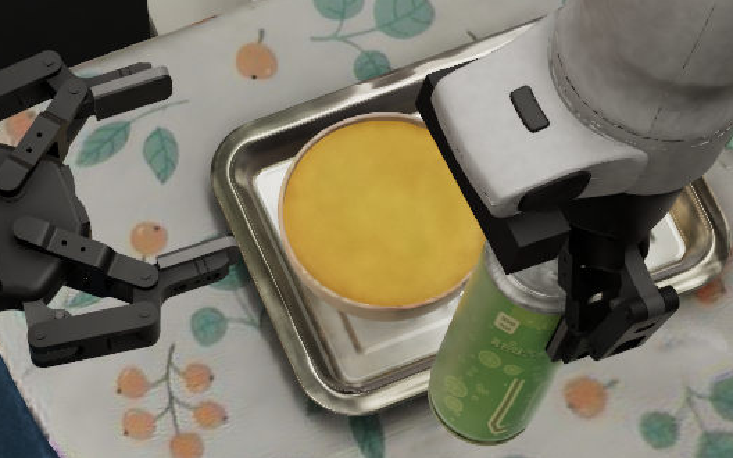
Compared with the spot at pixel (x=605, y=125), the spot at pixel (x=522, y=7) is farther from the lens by 0.5m.
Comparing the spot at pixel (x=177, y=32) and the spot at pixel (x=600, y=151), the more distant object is the spot at pixel (x=177, y=32).
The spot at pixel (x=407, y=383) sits 1.7m from the camera.
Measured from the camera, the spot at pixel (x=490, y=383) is 1.5m away.
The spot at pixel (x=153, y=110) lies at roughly 1.8m from the camera.
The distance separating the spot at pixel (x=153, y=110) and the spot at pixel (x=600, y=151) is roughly 0.5m.
